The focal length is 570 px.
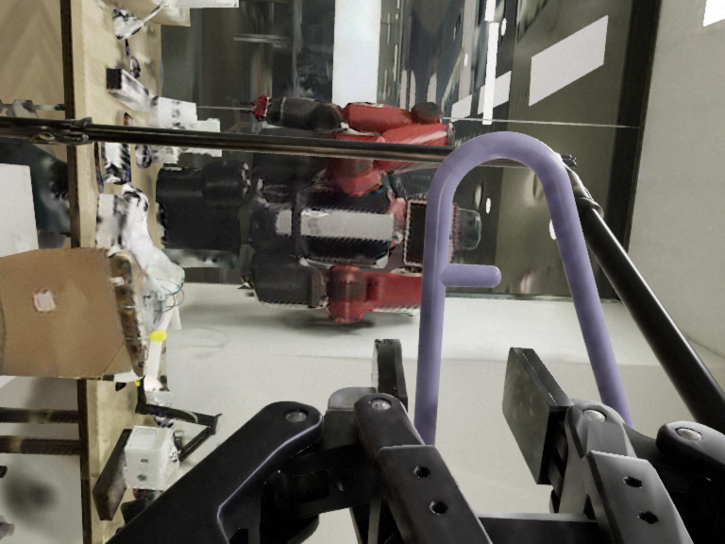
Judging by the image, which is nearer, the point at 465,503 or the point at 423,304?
the point at 465,503

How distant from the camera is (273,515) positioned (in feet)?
0.41

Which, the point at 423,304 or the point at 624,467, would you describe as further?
the point at 423,304

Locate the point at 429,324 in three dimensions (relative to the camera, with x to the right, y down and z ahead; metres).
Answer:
(0.019, 0.014, 0.158)

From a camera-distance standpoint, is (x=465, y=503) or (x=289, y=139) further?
(x=289, y=139)

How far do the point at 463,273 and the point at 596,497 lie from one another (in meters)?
0.07

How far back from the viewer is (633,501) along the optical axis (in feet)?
0.30

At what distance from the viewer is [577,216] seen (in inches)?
5.94

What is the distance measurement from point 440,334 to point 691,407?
24.2 centimetres

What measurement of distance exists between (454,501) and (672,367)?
12.32 inches

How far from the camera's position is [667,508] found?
0.09 m

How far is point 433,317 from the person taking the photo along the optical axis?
0.16 meters

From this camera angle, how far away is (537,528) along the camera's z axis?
96mm

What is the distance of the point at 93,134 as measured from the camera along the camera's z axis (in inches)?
24.57

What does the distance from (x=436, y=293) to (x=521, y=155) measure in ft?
0.14

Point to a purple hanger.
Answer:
(429, 377)

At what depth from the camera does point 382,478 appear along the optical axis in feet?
0.33

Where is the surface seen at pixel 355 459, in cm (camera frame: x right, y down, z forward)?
(-0.2, 4.0, 12.3)
